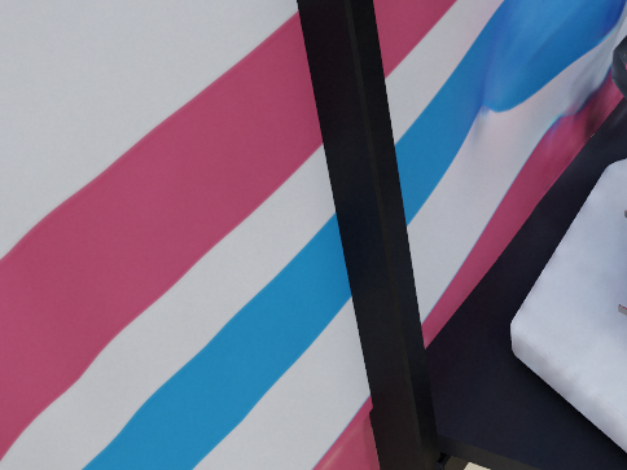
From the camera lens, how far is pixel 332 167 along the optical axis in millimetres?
626

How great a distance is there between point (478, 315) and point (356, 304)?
175mm

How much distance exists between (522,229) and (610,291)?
12.4 centimetres

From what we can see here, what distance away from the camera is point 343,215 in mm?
643

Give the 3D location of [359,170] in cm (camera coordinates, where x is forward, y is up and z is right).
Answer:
(61.6, 3.3, 2.3)

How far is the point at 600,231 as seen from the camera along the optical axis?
0.839 m

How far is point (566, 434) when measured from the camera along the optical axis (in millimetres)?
735

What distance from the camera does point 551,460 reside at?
72.1 cm

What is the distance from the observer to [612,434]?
715 millimetres

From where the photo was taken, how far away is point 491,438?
0.742 meters

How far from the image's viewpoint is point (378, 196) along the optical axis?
62.1cm

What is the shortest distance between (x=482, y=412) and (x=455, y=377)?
37 mm

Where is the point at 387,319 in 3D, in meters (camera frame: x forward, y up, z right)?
(0.675, -0.047, 0.042)

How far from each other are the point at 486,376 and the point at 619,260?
0.122 m

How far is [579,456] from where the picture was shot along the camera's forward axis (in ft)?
2.360

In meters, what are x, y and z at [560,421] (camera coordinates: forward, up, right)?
(0.744, -0.115, 0.152)

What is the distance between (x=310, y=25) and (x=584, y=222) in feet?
1.136
